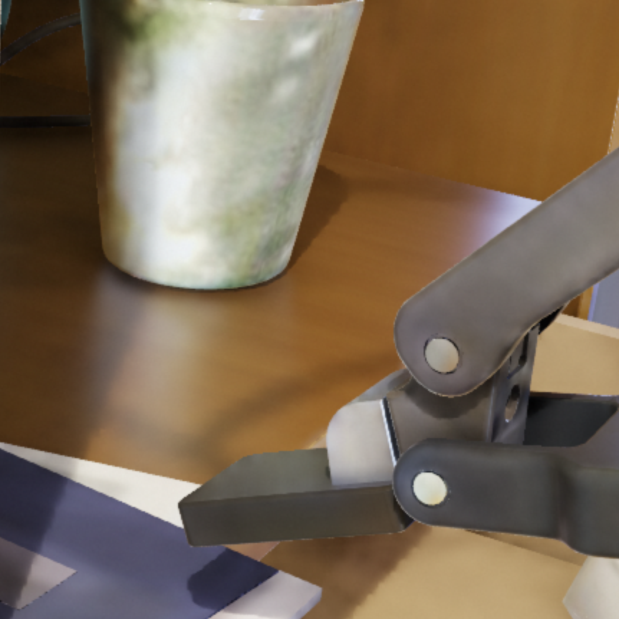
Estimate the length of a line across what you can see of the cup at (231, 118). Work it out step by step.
Actual size ≈ 6.0 cm
Endpoints: (90, 118), (329, 118)
Apparent size = 329 - 90 = 239 px
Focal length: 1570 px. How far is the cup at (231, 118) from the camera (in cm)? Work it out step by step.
Depth = focal length × actual size / apparent size = 1570 × 6.0 / 239 = 39.4 cm
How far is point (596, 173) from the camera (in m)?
0.186
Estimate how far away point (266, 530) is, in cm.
22.5
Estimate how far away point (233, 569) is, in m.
0.269
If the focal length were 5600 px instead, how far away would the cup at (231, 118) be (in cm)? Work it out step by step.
Depth = focal length × actual size / apparent size = 5600 × 6.0 / 239 = 140.6 cm
